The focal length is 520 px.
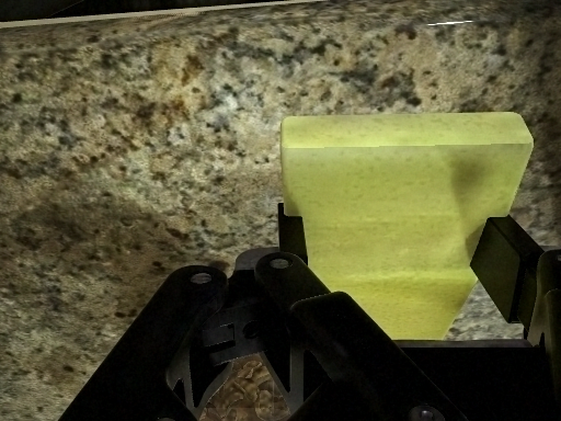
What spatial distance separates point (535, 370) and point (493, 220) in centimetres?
6.5

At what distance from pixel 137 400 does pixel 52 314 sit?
0.330 m

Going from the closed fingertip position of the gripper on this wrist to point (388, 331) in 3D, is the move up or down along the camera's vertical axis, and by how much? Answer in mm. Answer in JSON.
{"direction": "down", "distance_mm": 45}

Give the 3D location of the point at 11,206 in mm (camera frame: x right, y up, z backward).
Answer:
(-163, 2, -316)

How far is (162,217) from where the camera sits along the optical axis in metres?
0.321

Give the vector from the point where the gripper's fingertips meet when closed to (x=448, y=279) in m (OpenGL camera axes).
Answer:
(0.022, -0.019, -0.002)

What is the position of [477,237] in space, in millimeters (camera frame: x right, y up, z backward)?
(60, -8, -159)

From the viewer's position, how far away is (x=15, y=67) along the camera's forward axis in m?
0.262

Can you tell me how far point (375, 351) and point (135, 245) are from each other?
270 millimetres

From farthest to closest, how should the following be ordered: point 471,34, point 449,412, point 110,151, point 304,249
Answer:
point 110,151 → point 471,34 → point 304,249 → point 449,412

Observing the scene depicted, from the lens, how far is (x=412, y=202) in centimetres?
15.0

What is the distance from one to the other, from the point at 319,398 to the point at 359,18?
0.208 meters

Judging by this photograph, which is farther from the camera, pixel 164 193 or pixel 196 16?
pixel 164 193

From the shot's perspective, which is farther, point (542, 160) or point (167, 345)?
point (542, 160)

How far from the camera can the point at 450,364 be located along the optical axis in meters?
0.095

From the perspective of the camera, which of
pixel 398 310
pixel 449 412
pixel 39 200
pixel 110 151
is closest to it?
pixel 449 412

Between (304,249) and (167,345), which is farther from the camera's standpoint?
(304,249)

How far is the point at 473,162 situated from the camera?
13.9 centimetres

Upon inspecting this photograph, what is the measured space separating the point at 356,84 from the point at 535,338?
179 mm

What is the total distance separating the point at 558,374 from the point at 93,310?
13.62 inches

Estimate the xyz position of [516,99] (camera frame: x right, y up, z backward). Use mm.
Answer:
(122, 58, -270)

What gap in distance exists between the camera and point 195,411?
0.111 meters

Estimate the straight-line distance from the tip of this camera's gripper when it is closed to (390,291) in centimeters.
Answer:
2.7

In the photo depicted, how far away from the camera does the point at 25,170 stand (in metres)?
0.299

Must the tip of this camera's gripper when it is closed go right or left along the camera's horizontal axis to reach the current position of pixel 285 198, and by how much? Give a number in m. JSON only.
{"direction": "left", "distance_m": 0.033}

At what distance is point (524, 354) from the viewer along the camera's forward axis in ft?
0.318

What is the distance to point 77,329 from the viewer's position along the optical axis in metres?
0.390
